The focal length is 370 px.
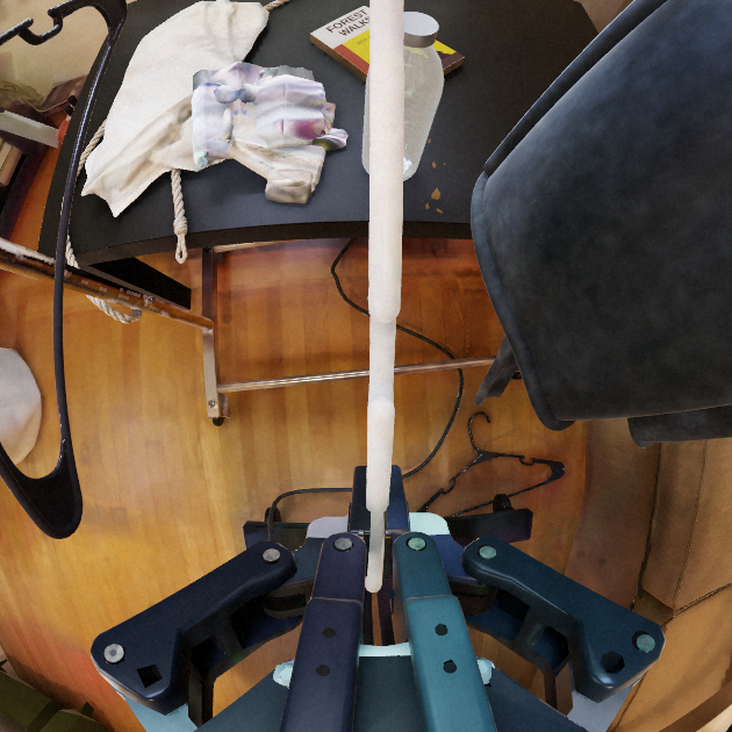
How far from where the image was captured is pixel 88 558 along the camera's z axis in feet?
2.56

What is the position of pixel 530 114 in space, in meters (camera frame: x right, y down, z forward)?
(0.044, -0.067, 0.076)

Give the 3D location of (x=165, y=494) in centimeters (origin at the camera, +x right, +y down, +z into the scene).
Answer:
(-50.1, 32.2, 79.4)

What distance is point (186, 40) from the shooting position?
31.0 centimetres

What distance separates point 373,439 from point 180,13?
64.3 cm

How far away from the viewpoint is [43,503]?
0.14 m

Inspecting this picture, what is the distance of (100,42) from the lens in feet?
2.13

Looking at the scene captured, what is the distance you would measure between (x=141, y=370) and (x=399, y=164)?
0.92 m

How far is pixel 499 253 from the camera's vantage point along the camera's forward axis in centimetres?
9.0

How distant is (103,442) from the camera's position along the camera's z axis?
2.585 feet

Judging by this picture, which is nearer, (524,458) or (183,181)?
(183,181)

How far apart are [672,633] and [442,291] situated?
2.929 ft

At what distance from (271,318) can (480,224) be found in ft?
2.47

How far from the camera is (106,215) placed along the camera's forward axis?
35.2 cm

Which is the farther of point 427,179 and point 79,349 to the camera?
point 79,349

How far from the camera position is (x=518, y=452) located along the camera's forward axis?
82.8 centimetres

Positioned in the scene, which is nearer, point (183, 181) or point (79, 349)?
point (183, 181)
